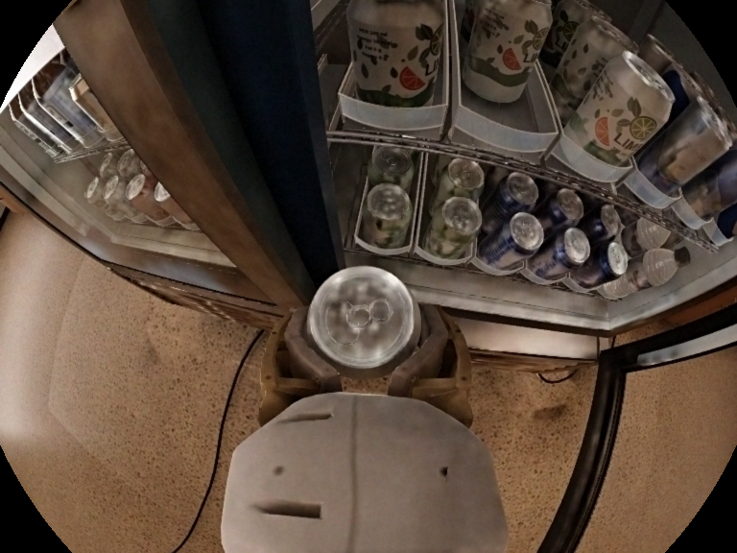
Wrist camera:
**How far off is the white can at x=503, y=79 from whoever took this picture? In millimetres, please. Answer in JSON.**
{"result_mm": 188}

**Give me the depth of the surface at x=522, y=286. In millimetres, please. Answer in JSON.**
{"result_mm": 496}

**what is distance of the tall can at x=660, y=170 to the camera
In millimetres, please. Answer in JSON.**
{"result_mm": 144}

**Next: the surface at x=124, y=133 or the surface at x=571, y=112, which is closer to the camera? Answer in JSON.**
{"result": "surface at x=124, y=133"}

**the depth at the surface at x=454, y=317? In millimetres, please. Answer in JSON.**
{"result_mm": 526}

